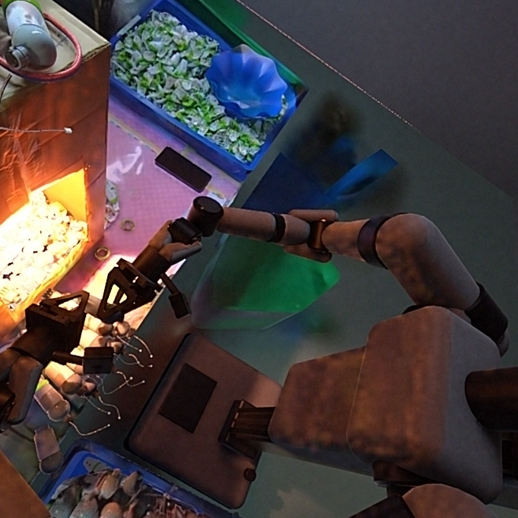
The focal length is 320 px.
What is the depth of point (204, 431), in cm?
118.7
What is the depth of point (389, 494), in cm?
34.9
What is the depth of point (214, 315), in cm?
134.2
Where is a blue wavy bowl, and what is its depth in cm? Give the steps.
Location: (233, 71)
Opposite edges: (228, 50), (265, 117)
Span in the image = sqrt((265 - 228)^2 + (117 - 50)^2) = 77 px
Physical span ≈ 22.5 cm
Depth = focal length * physical span / span in the image = 320 * 22.5 / 77 = 93.5 cm
